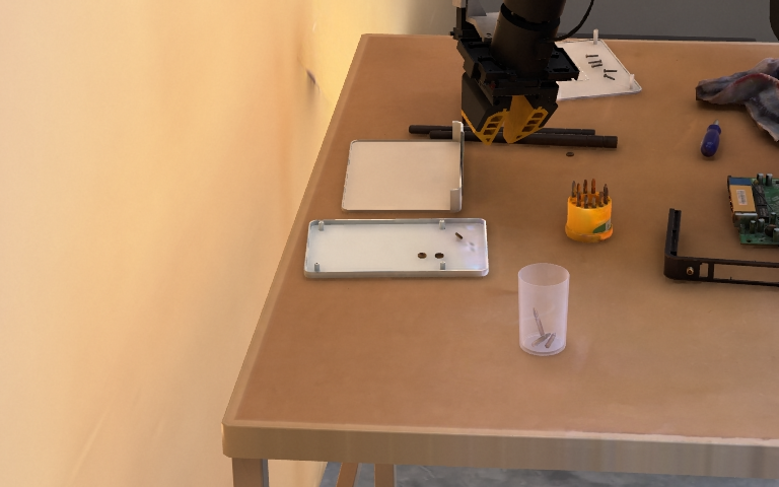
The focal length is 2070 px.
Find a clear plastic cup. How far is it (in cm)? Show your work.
Location: (535, 323)
Edges: (544, 263), (544, 356)
Size in pixels = 356 - 263 = 93 px
Physical size: about 8.0 cm
Depth = focal length * physical size / size in pixels = 2070 * 8.0 / 93 = 178.1 cm
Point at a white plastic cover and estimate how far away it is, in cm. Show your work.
Location: (350, 245)
Edges: (306, 249), (486, 247)
Size in pixels = sqrt((486 - 306)^2 + (249 - 247)^2) = 180 px
Physical size: about 17.0 cm
Depth = focal length * physical size / size in pixels = 2070 * 17.0 / 180 = 195.5 cm
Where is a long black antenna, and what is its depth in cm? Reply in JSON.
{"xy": [543, 139], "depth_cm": 216.1}
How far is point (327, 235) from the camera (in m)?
1.980
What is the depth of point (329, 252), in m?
1.948
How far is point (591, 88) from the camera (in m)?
2.299
